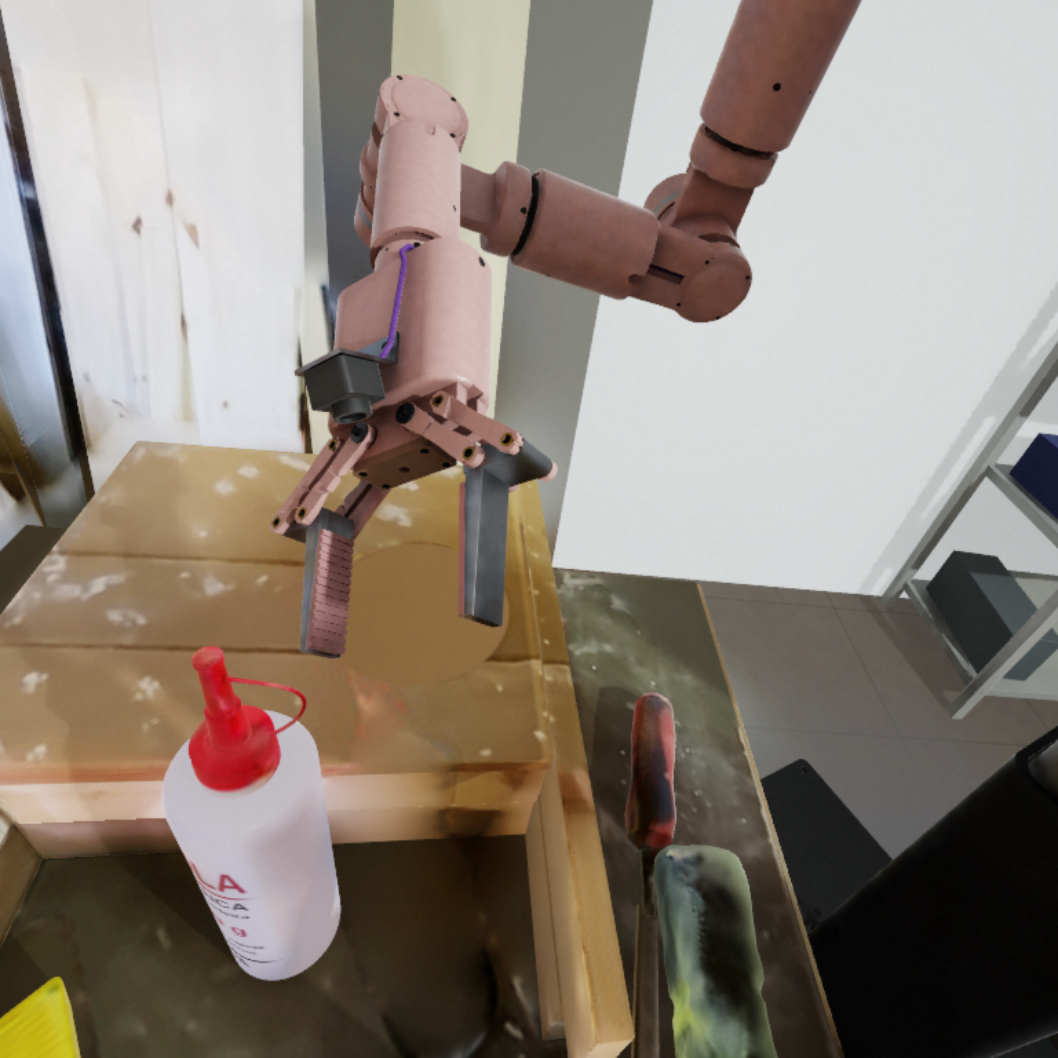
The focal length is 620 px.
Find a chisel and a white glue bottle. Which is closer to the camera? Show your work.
Chisel: at (656, 736), depth ≈ 46.8 cm
White glue bottle: at (262, 915), depth ≈ 28.7 cm
Comparison: 28.7 < 46.8
Answer: white glue bottle
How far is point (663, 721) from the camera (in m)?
0.48
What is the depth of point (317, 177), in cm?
90.9
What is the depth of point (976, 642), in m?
1.63
